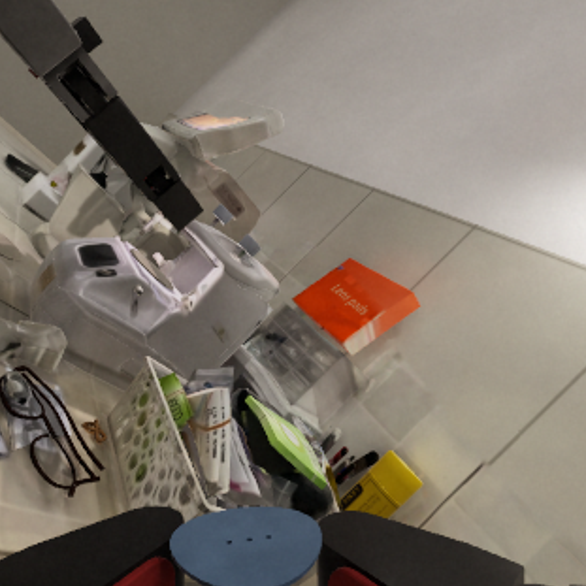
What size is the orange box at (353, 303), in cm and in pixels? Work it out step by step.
Real span ≈ 15.5 cm
Opposite edges: (321, 327), (388, 278)
Span in the image = √((388 - 321)² + (327 - 278)²) = 83 px
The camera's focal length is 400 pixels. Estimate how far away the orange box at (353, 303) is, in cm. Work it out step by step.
Depth = focal length · real span / span in the image = 400 · 15.5 / 83 = 74.7 cm
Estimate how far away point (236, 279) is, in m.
0.52
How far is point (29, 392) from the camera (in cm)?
33.2
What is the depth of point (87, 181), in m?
0.65
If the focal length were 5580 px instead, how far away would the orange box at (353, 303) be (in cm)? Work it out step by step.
Depth = focal length · real span / span in the image = 5580 · 15.5 / 83 = 1042.0 cm
